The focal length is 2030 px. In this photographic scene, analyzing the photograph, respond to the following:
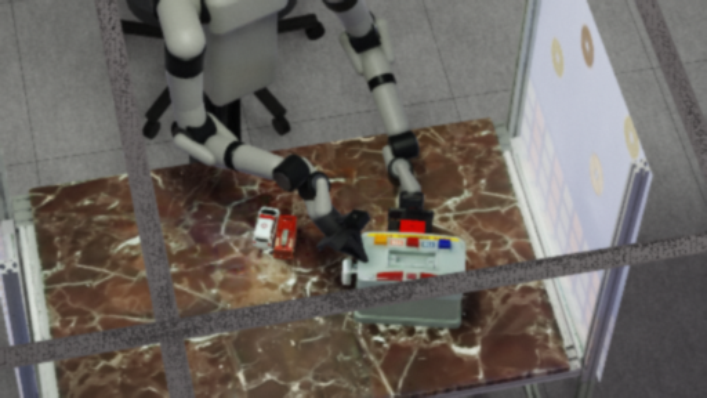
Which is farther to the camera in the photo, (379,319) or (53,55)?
(53,55)

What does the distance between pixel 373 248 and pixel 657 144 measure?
5.206 feet

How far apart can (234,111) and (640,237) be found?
1297mm

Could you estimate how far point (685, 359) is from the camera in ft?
17.508

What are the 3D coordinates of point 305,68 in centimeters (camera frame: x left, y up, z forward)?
(13.8, 37.8, 587.8)

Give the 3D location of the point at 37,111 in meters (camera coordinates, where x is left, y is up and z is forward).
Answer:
(0.895, 0.249, 5.753)

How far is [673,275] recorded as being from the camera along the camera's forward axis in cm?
549.3

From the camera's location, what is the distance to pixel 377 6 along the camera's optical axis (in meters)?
6.027

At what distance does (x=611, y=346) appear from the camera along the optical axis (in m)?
5.354

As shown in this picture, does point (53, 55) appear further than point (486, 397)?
Yes

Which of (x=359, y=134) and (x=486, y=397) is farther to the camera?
(x=359, y=134)

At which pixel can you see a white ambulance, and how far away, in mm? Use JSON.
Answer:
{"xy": [264, 239], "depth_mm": 4559}

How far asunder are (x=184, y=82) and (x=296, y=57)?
1585 millimetres

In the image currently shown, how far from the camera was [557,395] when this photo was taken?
207.06 inches

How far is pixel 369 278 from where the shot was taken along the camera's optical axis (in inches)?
171.26

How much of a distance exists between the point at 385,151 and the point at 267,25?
0.394m

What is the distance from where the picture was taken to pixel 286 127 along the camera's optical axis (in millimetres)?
5695

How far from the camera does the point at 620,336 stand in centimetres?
537.3
